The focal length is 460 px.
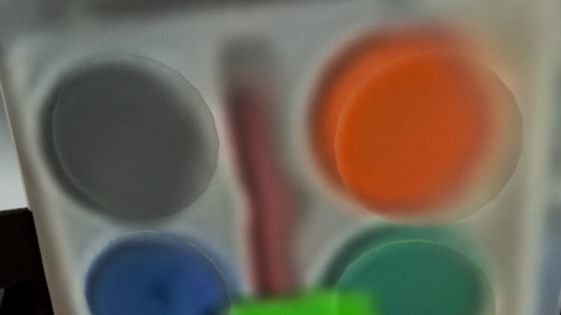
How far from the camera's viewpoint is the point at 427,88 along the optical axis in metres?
0.054

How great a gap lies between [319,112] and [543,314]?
0.043 meters

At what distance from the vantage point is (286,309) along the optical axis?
6.9cm

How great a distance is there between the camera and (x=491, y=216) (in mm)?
60

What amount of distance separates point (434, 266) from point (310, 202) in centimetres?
1.9

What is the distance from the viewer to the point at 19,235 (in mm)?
65

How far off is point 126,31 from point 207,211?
0.026m

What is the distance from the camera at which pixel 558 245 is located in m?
0.060

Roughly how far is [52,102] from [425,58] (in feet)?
0.158

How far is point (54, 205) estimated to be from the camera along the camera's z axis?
2.64 inches

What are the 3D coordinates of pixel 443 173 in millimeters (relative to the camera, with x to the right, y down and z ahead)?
(20, 2, 58)

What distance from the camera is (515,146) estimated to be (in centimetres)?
5.6

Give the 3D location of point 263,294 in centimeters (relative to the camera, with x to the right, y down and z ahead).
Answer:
(-0.2, 2.0, 6.8)

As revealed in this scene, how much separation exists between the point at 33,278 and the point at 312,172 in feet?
0.147

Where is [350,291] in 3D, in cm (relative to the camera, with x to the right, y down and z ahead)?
(1.0, 1.9, 6.5)

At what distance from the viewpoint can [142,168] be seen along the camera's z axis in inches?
2.45

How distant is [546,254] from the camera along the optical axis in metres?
0.061

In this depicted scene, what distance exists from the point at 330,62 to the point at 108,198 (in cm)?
3.6
